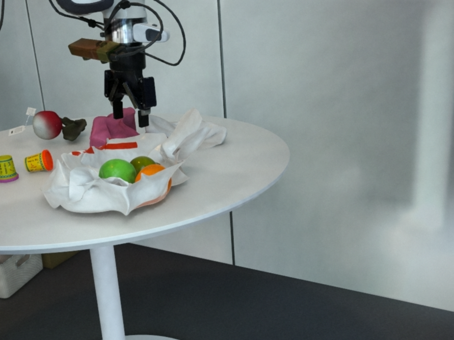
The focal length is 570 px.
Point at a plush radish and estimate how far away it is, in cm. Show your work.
Pixel: (53, 123)
Endpoints: (46, 139), (49, 110)
Apparent size = √((49 - 46)² + (139 - 110)²) = 29 px
Real size ≈ 7.9 cm
Depth = focal length × real size / apparent size = 570 × 7.9 / 29 = 155.3 cm
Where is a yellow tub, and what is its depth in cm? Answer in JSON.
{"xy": [34, 165], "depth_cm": 134.5}
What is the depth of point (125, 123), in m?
1.45
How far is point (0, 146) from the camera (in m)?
1.61
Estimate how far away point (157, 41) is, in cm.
111.2
